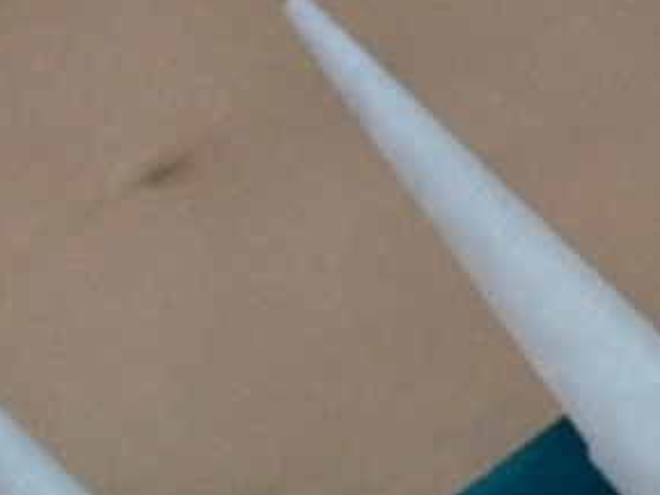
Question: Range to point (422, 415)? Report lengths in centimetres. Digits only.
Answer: 53.3

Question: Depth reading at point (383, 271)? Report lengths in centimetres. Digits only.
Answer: 54.4

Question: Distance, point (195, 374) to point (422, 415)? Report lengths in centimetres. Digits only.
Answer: 2.9

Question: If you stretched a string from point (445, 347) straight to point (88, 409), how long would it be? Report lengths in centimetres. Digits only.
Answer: 4.6

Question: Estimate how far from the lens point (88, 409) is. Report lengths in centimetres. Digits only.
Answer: 53.2

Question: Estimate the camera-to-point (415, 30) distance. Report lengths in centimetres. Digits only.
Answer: 56.5

